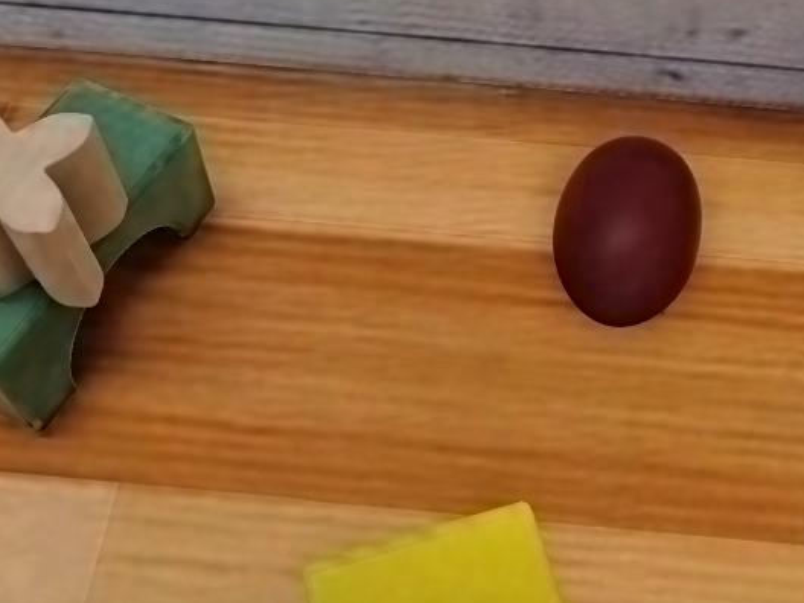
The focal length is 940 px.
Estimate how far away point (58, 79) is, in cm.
23.3
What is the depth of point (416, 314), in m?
0.198
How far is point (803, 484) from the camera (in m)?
0.179
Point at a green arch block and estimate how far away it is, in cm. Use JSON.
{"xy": [15, 358], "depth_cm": 16.2}
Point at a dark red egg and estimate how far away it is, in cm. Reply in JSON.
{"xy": [634, 261], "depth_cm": 19.3}
